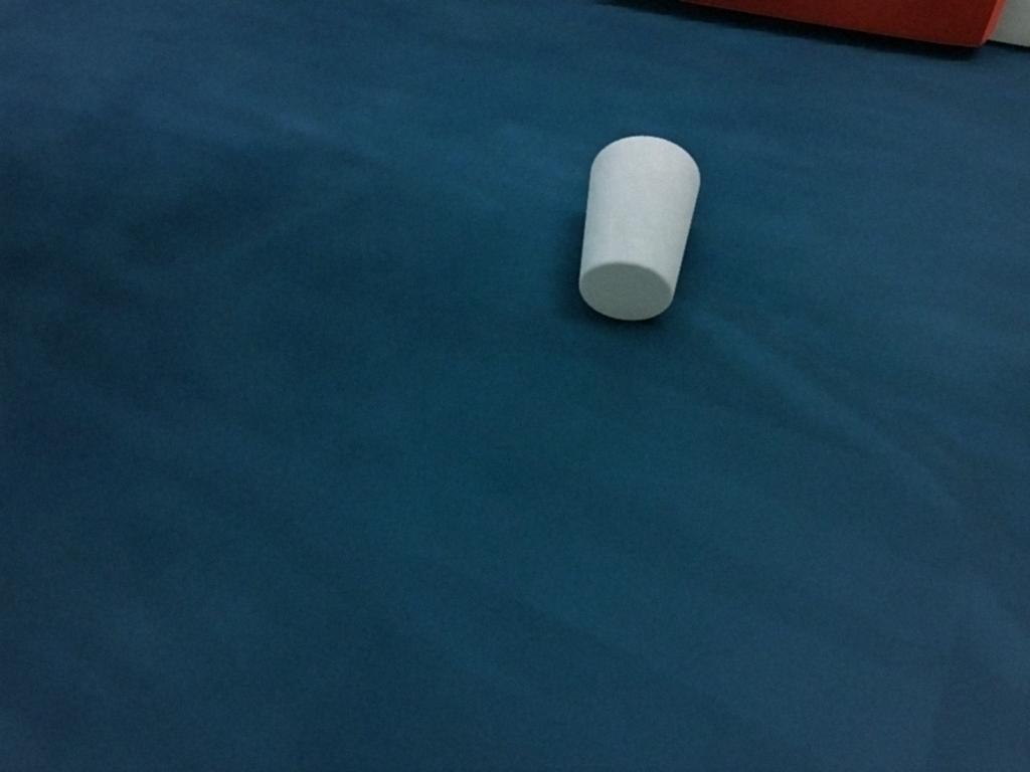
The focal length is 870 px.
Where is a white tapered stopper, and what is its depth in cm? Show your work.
Pixel: (660, 200)
Edges: (612, 317), (654, 137)
Size in pixels = sqrt((654 - 612)^2 + (317 - 137)^2) = 185 px
Physical size ≈ 3.2 cm
Depth = focal length * physical size / size in pixels = 870 * 3.2 / 185 = 15.0 cm
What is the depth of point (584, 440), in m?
0.14
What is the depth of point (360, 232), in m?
0.17
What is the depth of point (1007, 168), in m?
0.17
